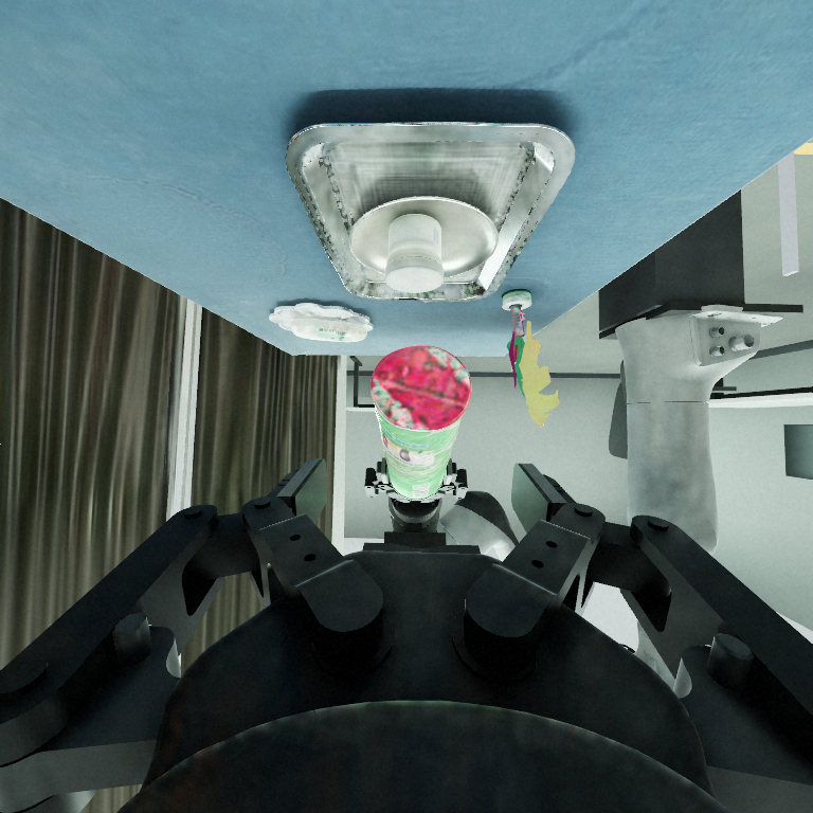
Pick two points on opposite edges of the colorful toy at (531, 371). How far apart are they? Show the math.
Physical size ≈ 18.2 cm
Edges: (508, 291), (545, 418)
Apparent size = √((545 − 508)² + (418 − 291)²) = 132 px
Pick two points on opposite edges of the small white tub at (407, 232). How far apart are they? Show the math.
Physical size ≈ 4.6 cm
Edges: (388, 239), (441, 239)
Apparent size = 441 − 388 = 53 px
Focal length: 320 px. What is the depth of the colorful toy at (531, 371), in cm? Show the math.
Distance = focal length × physical size ÷ apparent size = 320 × 18.2 ÷ 132 = 44.1 cm
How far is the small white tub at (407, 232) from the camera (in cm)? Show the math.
Distance = focal length × physical size ÷ apparent size = 320 × 4.6 ÷ 53 = 27.8 cm
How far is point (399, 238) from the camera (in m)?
0.271
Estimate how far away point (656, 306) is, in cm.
49.4
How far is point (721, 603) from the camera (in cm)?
6.5
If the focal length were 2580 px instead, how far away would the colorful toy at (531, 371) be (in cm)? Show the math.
Distance = focal length × physical size ÷ apparent size = 2580 × 18.2 ÷ 132 = 355.7 cm
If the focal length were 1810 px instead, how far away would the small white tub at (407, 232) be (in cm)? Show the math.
Distance = focal length × physical size ÷ apparent size = 1810 × 4.6 ÷ 53 = 157.1 cm
